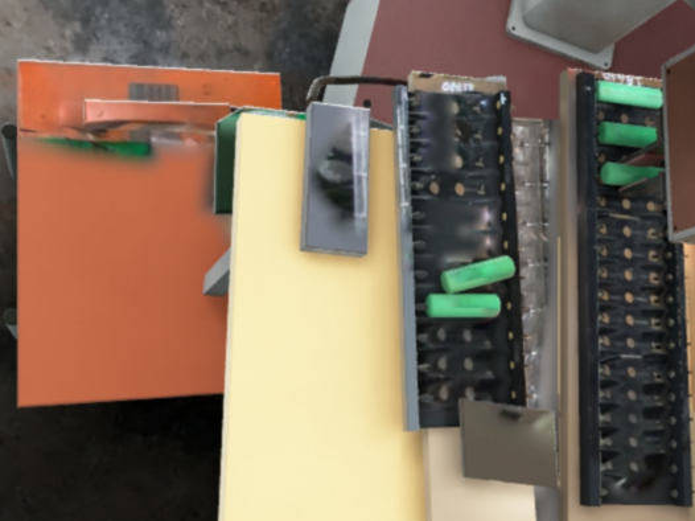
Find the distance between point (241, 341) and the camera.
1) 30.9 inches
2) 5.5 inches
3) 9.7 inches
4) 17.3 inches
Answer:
1
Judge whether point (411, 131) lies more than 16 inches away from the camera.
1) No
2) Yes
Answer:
2
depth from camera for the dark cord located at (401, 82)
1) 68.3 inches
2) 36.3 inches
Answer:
2
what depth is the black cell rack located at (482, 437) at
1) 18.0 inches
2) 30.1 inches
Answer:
2
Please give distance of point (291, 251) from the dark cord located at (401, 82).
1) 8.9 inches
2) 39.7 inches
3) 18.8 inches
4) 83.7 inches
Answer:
1
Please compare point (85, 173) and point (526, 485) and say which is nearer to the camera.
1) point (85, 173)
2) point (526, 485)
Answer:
2
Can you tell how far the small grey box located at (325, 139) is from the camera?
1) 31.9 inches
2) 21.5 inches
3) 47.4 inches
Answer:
1
